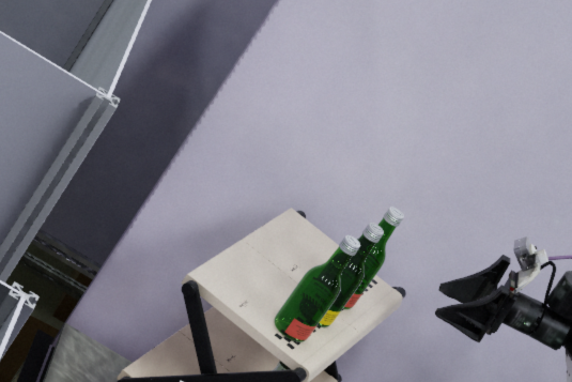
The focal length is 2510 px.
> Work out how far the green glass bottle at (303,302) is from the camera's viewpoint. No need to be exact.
13 ft
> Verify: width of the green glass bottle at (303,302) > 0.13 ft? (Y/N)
Y
